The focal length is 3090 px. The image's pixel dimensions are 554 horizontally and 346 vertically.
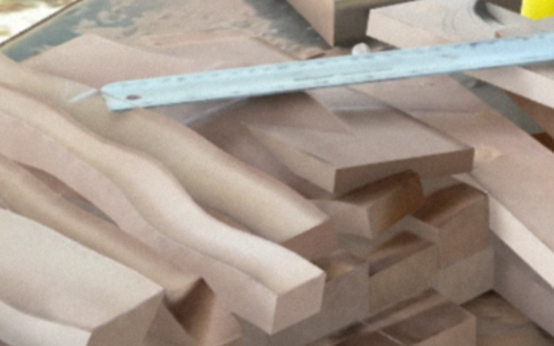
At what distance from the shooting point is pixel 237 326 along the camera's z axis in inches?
56.58

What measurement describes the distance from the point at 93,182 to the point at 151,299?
17.1 centimetres

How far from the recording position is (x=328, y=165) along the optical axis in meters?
1.56

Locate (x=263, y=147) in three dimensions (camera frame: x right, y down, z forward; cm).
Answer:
(-0.7, -1.4, 162.5)

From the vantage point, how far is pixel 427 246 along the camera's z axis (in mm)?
1552

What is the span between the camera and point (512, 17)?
175.9cm

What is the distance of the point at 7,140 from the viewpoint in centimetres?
161.1

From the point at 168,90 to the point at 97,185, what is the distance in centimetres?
11.8

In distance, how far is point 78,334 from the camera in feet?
4.57

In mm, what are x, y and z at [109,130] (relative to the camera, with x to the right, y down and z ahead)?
(-88, -23, 1627)

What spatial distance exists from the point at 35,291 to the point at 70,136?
170 millimetres

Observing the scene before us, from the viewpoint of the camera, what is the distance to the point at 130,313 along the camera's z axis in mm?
1394

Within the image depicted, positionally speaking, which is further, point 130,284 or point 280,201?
point 280,201

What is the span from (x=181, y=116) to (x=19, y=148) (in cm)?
10.5

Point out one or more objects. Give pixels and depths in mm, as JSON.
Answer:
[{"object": "short board", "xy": [378, 139], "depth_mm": 1608}]

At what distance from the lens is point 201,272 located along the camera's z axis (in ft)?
4.87

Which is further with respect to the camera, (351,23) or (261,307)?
(351,23)

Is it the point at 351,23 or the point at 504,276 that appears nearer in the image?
the point at 504,276
